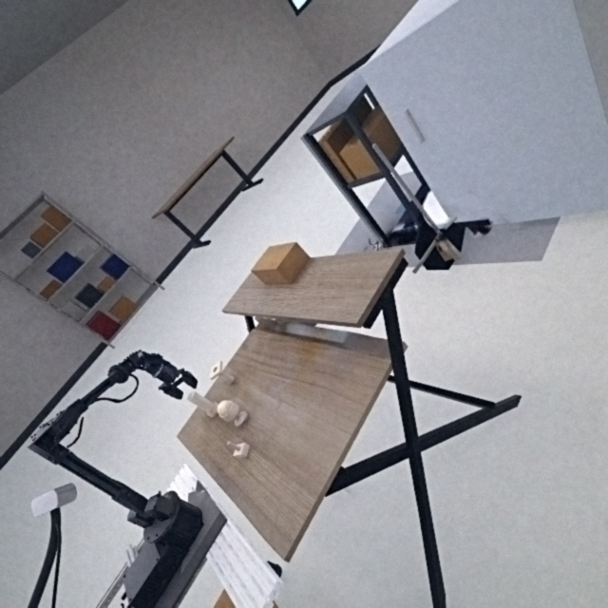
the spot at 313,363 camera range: 922 mm
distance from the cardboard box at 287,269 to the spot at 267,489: 520 mm
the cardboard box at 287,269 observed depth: 974 mm
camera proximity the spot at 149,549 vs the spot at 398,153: The spot at 149,549
